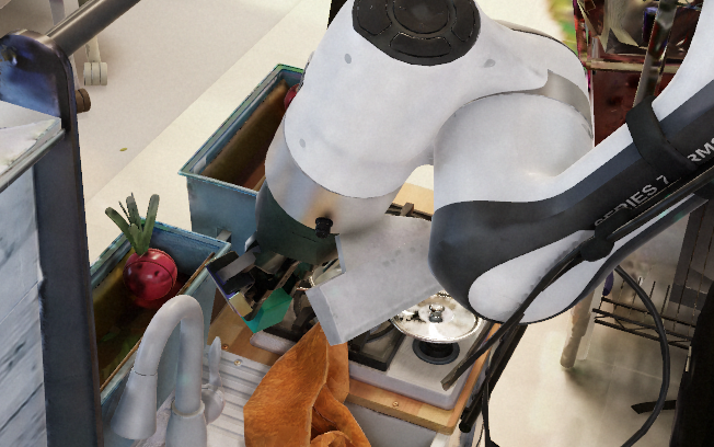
[INFO] true distance the point at (396, 36) to the grey faucet lever at (211, 414) (mm): 596
[INFO] the point at (580, 293) distance to camera (mm): 746
[INFO] how much farther the chair at (93, 64) is than the grey faucet lever at (211, 414) (mm): 1665
[INFO] camera distance the red radish at (144, 265) minus the point at (334, 184) (mm): 400
[INFO] the grey faucet spout at (140, 389) distance to camera (mm): 1061
[INFO] the point at (98, 54) camera distance (mm): 2883
[INFO] the point at (103, 248) range from camera (mm): 2431
